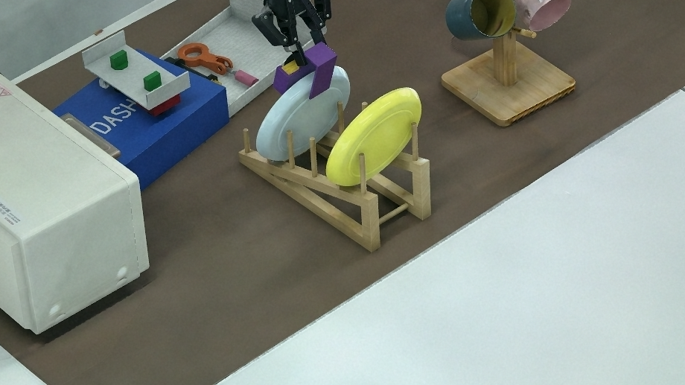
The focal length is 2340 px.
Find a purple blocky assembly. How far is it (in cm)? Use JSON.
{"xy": [318, 61], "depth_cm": 347.1}
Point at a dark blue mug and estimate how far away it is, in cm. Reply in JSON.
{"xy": [476, 20], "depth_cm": 372.4}
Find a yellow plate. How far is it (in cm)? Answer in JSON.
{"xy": [383, 126], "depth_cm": 342.1}
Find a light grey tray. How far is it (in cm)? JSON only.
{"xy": [106, 49], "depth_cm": 374.5}
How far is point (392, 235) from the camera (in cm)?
353.5
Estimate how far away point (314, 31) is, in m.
3.499
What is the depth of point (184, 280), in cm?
348.8
